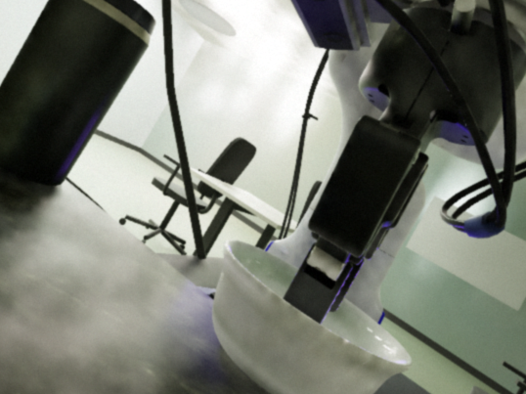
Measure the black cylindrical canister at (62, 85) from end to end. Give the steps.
True size ≈ 14.5 cm
Opposite edges: (13, 173), (109, 4)
Size in the image = √((109 − 13)² + (173 − 4)²) = 194 px
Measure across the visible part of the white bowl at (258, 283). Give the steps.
True size ≈ 9.3 cm
Opposite edges: (216, 288), (376, 390)
Size in the image = √((376 − 216)² + (390 − 288)²) = 190 px
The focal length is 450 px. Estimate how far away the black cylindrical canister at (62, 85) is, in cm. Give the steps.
Distance = focal length × true size ÷ size in the image = 450 × 14.5 ÷ 194 = 33.6 cm
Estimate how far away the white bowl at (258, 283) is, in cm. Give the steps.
Distance = focal length × true size ÷ size in the image = 450 × 9.3 ÷ 190 = 22.0 cm
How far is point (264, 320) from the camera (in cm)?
21.5
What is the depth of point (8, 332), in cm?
16.3
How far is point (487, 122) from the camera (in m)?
0.223
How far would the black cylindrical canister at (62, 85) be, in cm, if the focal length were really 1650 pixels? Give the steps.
Distance = focal length × true size ÷ size in the image = 1650 × 14.5 ÷ 194 = 123.3 cm
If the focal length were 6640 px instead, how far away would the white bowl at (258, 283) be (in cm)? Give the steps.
Distance = focal length × true size ÷ size in the image = 6640 × 9.3 ÷ 190 = 325.0 cm
